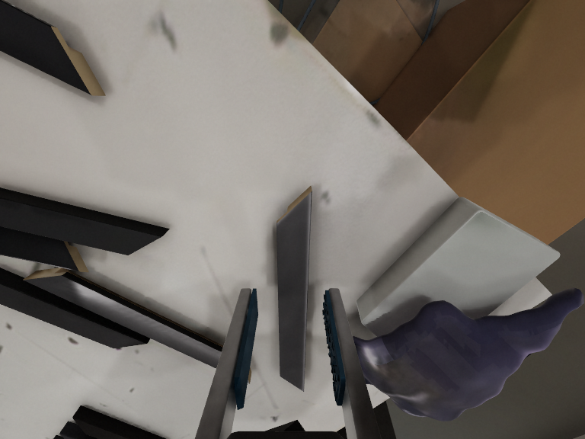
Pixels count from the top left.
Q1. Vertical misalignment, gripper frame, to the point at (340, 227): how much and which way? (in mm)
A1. 38 millimetres up

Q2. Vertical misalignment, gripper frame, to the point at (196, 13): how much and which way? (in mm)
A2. 142 millimetres up

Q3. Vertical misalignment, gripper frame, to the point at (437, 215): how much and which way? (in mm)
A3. 46 millimetres up

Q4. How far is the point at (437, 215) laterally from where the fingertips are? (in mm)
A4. 87 millimetres right

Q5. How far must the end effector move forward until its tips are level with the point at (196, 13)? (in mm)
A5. 23 millimetres

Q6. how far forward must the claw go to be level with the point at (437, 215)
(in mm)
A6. 22 millimetres

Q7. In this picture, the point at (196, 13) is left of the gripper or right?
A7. left

